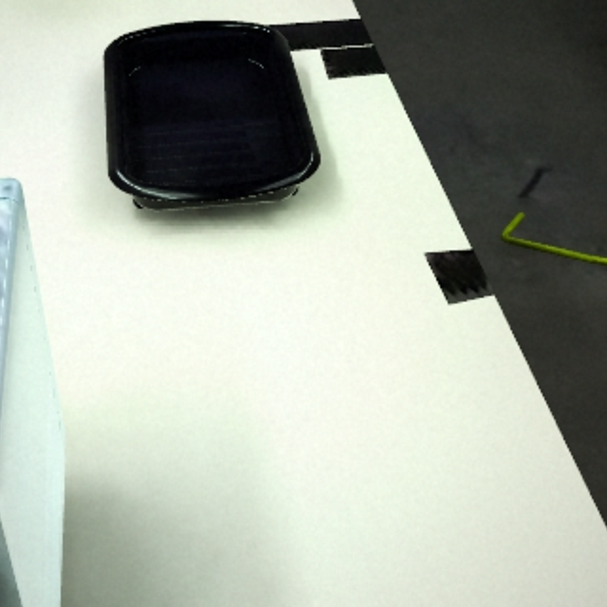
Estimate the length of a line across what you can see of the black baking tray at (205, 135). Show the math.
True span ≈ 15.1 cm
Edge pixels: (106, 121), (305, 106)
Span in the image = sqrt((305 - 106)^2 + (121 - 106)^2) = 200 px
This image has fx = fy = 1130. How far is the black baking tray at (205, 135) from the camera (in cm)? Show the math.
Distance from the camera = focal length * true span / span in the image = 1130 * 15.1 / 200 = 85.3 cm
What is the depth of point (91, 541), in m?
0.60
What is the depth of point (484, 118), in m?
2.30
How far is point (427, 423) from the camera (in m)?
0.66
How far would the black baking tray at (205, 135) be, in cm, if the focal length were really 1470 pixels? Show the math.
Distance from the camera = focal length * true span / span in the image = 1470 * 15.1 / 200 = 111.0 cm
